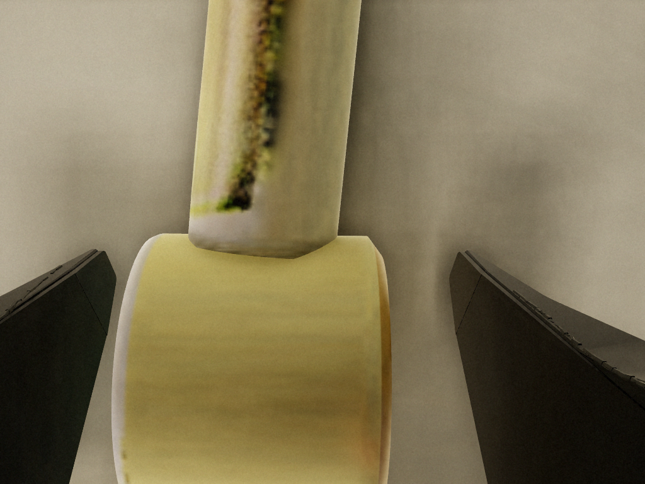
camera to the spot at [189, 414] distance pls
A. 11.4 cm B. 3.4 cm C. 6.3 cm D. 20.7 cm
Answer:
A. 11.4 cm
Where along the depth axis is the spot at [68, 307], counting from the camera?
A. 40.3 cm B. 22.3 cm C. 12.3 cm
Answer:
C. 12.3 cm
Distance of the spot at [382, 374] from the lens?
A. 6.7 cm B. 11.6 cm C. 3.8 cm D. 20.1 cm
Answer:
B. 11.6 cm
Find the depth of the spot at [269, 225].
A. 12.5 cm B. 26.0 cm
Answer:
A. 12.5 cm
